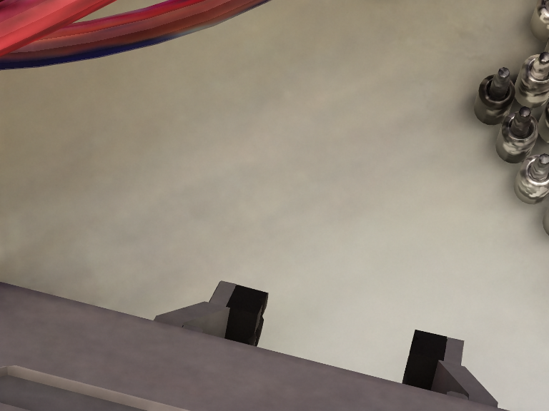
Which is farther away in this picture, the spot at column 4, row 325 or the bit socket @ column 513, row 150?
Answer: The bit socket @ column 513, row 150.
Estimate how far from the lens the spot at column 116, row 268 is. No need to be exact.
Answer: Around 21 in.
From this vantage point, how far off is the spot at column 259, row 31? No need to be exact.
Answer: Around 22 in.
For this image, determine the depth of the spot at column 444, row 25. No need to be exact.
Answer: Around 22 in.
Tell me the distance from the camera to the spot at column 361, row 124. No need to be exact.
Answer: Around 21 in.
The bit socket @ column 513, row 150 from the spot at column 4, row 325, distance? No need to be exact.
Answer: Around 9 in.
